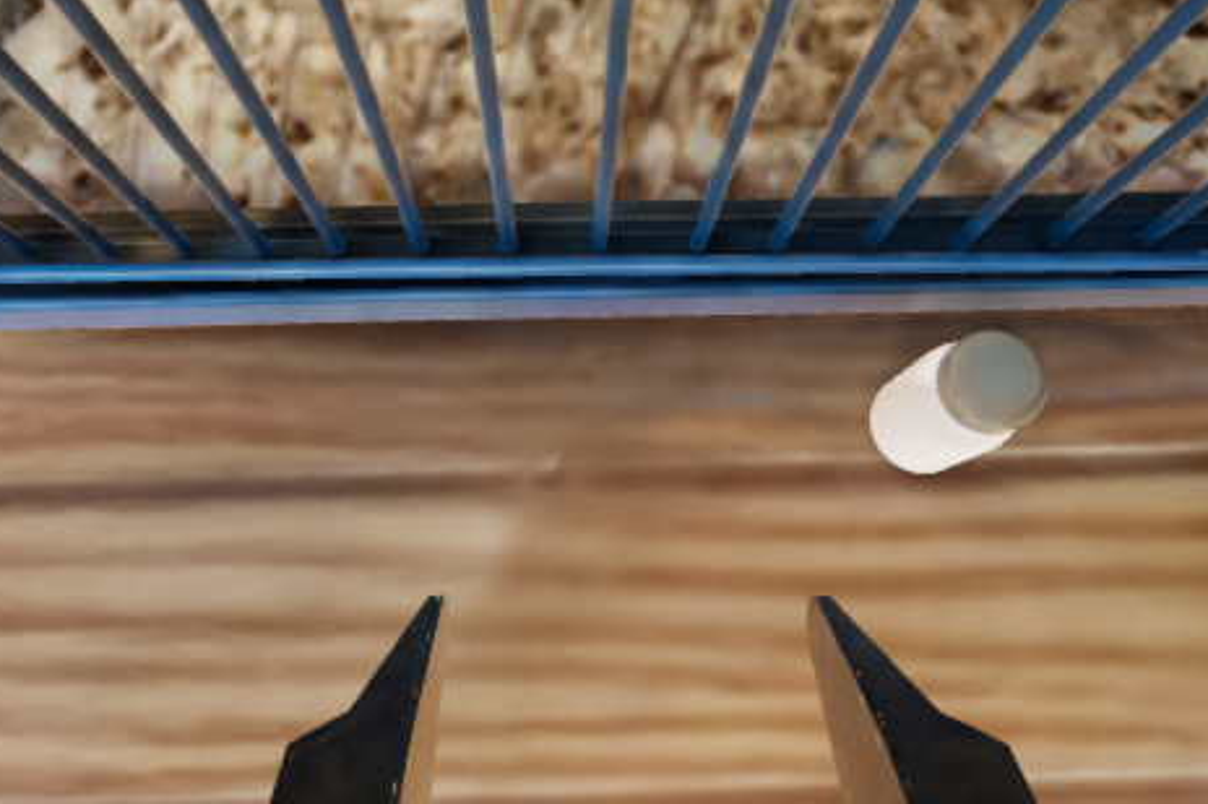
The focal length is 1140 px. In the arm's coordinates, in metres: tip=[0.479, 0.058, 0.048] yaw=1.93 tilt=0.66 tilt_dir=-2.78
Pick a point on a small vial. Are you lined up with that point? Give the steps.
Small vial: pixel (909, 415)
Where the gripper would land if it went straight down: (603, 614)
Error right in the image ≈ 0.063 m
Error up in the image ≈ 0.039 m
Image right, in the arm's axes = (cos(yaw), sin(yaw)) = (cos(1.93), sin(1.93)) = (-0.352, 0.936)
Image up, in the arm's axes = (-sin(yaw), cos(yaw)) = (-0.936, -0.352)
Move = error right × image right + error up × image up = 0.063 × (-0.352, 0.936) + 0.039 × (-0.936, -0.352) = (-0.059, 0.045) m
Target = tip + move = (0.479, 0.058) + (-0.059, 0.045) = (0.420, 0.103) m
Length of the move = √((-0.059)² + 0.045²) = 0.074 m
Lined up (within 0.02 m)? 0.074 ≥ 0.02, so no
